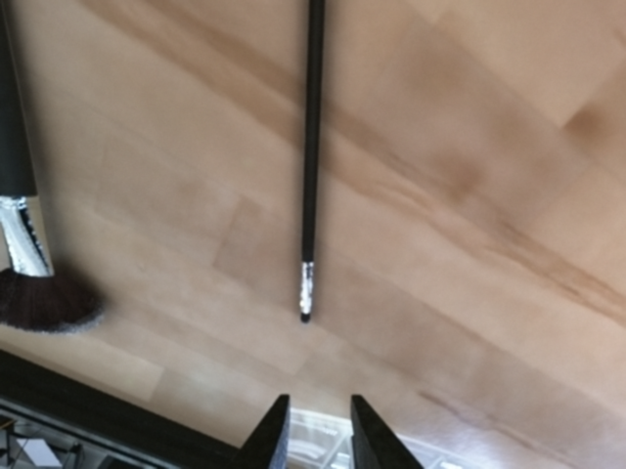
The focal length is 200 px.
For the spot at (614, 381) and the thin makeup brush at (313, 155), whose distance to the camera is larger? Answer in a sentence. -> Of the spot at (614, 381) and the thin makeup brush at (313, 155), the one farther from the camera is the spot at (614, 381).
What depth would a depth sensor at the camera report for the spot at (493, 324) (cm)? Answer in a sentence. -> The range from the camera to the spot at (493, 324) is 10.5 centimetres.
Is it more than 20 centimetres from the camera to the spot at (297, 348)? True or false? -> false
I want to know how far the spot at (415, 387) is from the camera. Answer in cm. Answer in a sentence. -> The range from the camera to the spot at (415, 387) is 12.4 centimetres.
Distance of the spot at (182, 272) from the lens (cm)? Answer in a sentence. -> The spot at (182, 272) lies at roughly 10.6 centimetres from the camera.
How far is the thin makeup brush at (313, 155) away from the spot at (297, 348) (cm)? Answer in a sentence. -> The real-world distance between the thin makeup brush at (313, 155) and the spot at (297, 348) is approximately 10.9 centimetres.
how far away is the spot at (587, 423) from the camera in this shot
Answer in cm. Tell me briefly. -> The spot at (587, 423) sits 12.5 centimetres from the camera.
